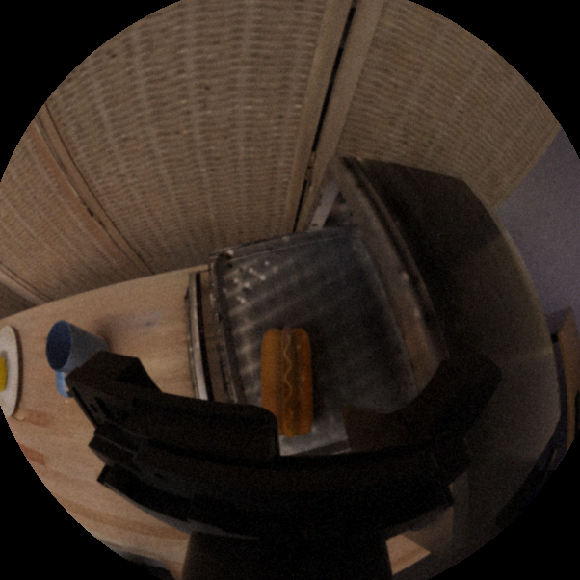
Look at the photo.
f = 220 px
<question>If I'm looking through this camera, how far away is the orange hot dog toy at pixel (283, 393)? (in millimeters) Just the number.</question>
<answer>173</answer>
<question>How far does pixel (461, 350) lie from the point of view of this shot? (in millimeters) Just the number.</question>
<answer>114</answer>
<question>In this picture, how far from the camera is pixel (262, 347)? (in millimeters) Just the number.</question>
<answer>198</answer>
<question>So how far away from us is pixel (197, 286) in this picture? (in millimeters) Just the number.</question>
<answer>304</answer>
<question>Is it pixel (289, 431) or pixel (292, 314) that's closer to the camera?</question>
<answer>pixel (289, 431)</answer>
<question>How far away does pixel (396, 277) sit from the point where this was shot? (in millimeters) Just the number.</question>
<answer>138</answer>
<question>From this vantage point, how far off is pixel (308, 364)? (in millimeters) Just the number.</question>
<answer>189</answer>
